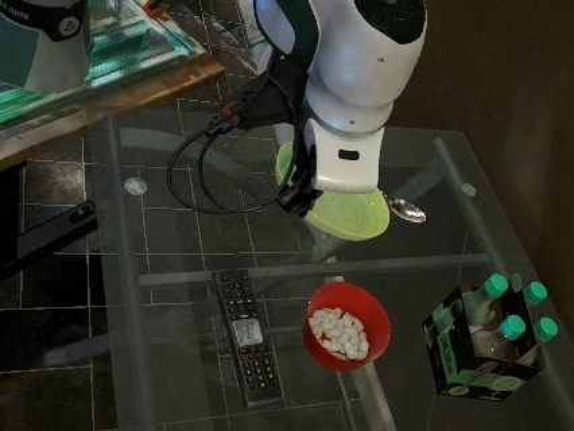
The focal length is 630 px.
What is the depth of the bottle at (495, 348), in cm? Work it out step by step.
Real span: about 3.8 cm
Edge pixels: (487, 331), (500, 359)
Span in pixels = sqrt((500 - 487)^2 + (359 - 331)^2) = 31 px
Depth = focal length * real span / span in pixels = 630 * 3.8 / 31 = 77.2 cm
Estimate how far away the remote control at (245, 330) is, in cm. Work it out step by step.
Real span: about 18.6 cm
Edge pixels: (230, 270), (265, 409)
Span in pixels = sqrt((265 - 230)^2 + (409 - 270)^2) = 143 px
Depth = focal length * real span / span in pixels = 630 * 18.6 / 143 = 81.9 cm
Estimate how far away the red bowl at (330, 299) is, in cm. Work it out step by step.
Real span: about 12.0 cm
Edge pixels: (332, 370), (360, 286)
Span in pixels = sqrt((360 - 332)^2 + (370 - 286)^2) = 89 px
Depth = focal length * real span / span in pixels = 630 * 12.0 / 89 = 84.9 cm
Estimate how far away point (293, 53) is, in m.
0.583
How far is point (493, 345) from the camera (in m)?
0.804
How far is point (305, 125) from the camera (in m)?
0.642
